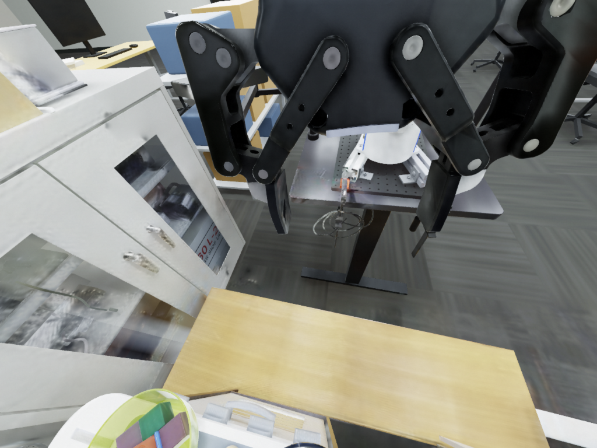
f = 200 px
how far away is the surface at <452, 102> from the cabinet door near <115, 177>
Use a full sentence. Measured point to point, the cabinet door near <115, 177> and the surface at <452, 102> are 779 mm apart.
How far is the surface at <248, 48> from me, looking through this camera? Use a full sentence. The camera is separated from the surface at <248, 48> by 79 mm.
I want the one farther from the camera, the cabinet door near <115, 177> or the green block near <166, 413>. Use a full sentence. Between the cabinet door near <115, 177> and the green block near <166, 413>, the one lying at greater depth is the cabinet door.
How far would I have to move to get from the surface at <14, 364> to the green block near <166, 413> in a straight line? Use a full sentence. Measured point to point, the surface at <14, 364> and the green block near <166, 413> are 477 mm apart.
the camera and the surface at <165, 99> less than 390 mm apart? True or false? False
Find the depth of the surface at <49, 83>. Use a full sentence. The z-distance from the camera to the surface at <49, 83> is 497 mm.
